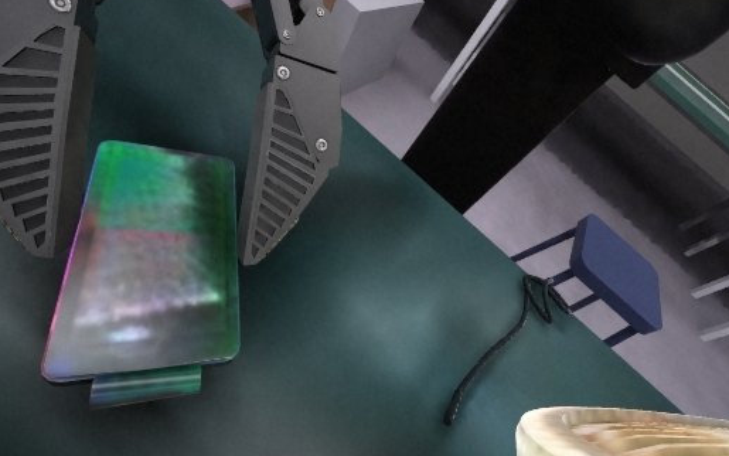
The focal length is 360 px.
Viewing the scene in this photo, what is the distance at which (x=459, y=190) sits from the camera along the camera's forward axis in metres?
0.592

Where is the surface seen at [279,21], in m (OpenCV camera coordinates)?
(-0.028, -0.071, 0.124)

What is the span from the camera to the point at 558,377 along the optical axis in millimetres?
236

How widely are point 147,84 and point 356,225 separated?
15.3 centimetres

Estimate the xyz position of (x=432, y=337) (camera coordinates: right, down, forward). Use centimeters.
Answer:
(4.2, 6.5, 21.2)

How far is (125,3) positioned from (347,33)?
1140 millimetres

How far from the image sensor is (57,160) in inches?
4.17

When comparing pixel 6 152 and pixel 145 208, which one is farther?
pixel 145 208

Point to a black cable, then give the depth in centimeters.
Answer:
(449, 417), 17.6 centimeters

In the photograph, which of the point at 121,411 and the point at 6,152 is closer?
the point at 6,152

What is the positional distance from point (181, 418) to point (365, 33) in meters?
1.435

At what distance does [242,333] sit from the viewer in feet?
0.564

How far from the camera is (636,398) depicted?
256 mm

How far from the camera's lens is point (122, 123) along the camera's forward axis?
0.206 metres

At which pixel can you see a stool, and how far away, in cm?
[595,240], 93.8 cm

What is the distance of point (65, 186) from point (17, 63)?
1.30 inches

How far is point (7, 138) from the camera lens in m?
0.102

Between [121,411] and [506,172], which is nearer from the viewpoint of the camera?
[121,411]

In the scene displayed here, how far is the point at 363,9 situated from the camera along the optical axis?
1210 mm
